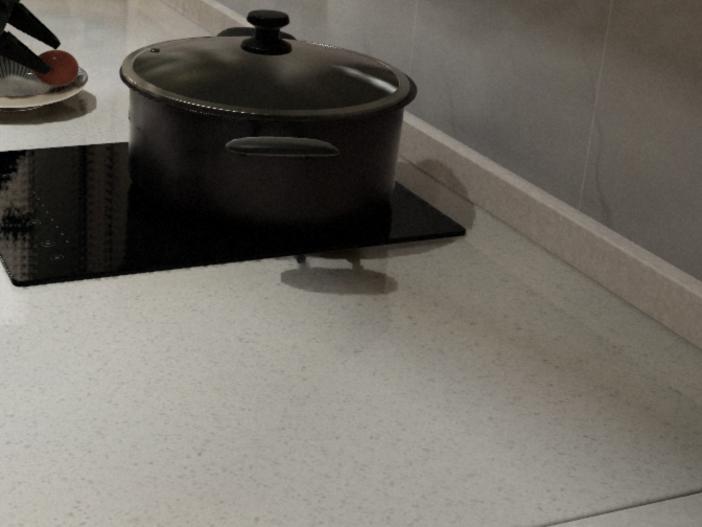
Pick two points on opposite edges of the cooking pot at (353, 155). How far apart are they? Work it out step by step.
Physical size: about 25.0 cm
Edges: (128, 147), (397, 154)
Size in the image = sqrt((397 - 128)^2 + (154 - 147)^2) = 269 px
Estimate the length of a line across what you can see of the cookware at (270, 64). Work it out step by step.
Physical size: about 27.0 cm
Edges: (122, 64), (390, 64)
Size in the image = 390 - 122 = 268 px
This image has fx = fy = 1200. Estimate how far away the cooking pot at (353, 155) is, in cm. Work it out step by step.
Depth = focal length * physical size / size in the image = 1200 * 25.0 / 269 = 111.5 cm
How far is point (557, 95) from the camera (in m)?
1.082
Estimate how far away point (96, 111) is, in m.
1.417
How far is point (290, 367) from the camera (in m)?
0.863
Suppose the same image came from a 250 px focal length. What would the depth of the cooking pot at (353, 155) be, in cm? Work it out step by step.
Depth = focal length * physical size / size in the image = 250 * 25.0 / 269 = 23.2 cm
